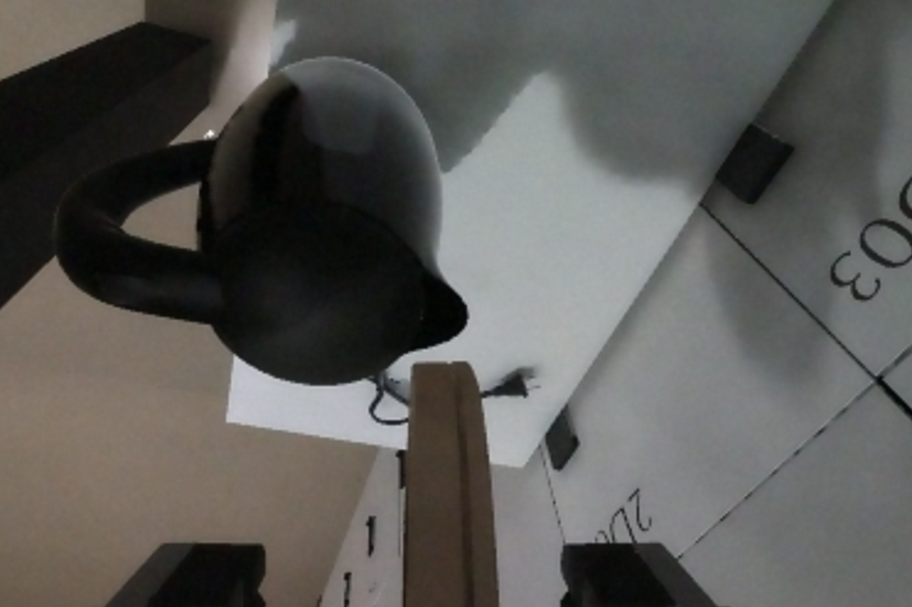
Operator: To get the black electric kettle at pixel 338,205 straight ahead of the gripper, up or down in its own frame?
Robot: up
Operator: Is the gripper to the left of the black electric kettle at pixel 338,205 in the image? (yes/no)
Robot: no
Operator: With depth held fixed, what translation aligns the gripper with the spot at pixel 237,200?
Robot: left by 0.08 m; up by 0.08 m
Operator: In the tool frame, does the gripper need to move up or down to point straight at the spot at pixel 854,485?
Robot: down
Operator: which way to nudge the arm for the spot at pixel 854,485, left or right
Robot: right
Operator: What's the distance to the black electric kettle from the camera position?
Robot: 0.23 m
